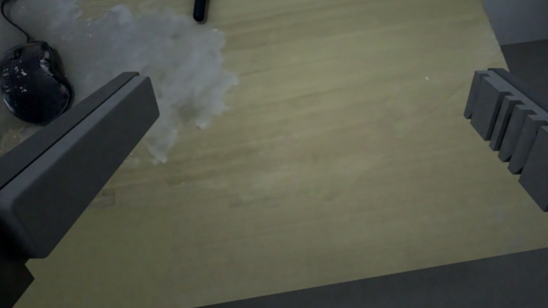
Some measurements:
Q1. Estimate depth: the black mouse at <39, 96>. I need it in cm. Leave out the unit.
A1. 38.8

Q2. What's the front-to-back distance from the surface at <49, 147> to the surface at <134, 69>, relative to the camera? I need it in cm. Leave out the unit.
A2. 35.8

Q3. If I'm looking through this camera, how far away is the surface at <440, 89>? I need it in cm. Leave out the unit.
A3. 37.2

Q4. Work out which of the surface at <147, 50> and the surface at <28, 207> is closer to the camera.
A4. surface at <28, 207>

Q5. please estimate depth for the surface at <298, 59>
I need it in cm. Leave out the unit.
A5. 39.8

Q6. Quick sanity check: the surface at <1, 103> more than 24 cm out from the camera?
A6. yes

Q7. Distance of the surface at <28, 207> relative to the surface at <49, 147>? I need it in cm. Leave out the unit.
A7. 1.1

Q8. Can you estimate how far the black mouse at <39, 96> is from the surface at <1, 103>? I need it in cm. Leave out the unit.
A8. 6.8

